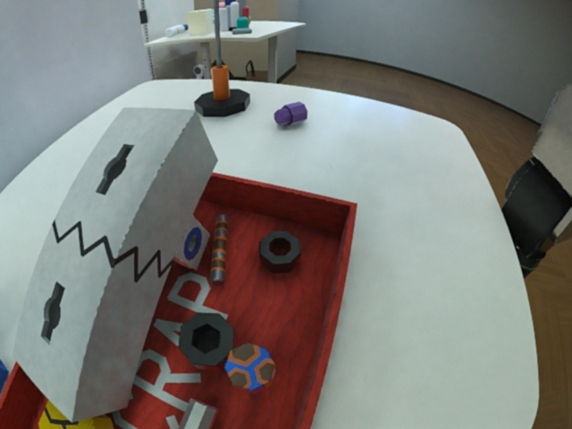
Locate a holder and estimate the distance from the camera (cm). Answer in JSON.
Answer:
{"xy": [227, 102], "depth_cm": 29.6}

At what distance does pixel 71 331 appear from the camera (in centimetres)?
6.7

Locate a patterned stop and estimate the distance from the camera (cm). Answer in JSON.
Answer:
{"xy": [253, 377], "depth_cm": 7.3}

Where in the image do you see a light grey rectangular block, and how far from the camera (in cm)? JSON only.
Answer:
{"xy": [103, 269], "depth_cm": 7.7}

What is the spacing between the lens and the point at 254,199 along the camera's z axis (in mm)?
171

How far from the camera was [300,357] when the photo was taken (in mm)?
115

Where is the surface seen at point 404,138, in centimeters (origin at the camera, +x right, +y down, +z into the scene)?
(14.2, -9.1, 28.0)

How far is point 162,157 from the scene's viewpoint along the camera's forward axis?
0.317 ft

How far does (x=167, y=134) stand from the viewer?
10.2 centimetres

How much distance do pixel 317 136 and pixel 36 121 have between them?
1.340 ft

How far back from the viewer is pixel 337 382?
4.34 inches

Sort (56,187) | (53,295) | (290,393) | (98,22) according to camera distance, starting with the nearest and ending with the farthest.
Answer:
(53,295), (290,393), (56,187), (98,22)

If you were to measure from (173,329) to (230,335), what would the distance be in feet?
0.14

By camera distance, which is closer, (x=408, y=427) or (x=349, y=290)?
(x=408, y=427)

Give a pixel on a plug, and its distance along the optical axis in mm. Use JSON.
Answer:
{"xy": [286, 113], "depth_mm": 266}

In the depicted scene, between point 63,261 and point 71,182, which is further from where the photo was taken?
point 71,182

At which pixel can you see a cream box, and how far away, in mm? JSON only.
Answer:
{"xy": [203, 17], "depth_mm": 818}

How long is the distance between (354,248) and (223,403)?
0.12 metres

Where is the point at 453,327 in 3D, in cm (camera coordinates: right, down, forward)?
(10.4, 7.0, 12.7)

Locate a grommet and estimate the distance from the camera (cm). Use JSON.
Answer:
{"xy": [208, 349], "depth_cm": 10.5}

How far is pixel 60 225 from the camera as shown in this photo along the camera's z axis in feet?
0.28

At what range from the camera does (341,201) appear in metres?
0.15

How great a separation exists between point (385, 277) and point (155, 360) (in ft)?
0.47
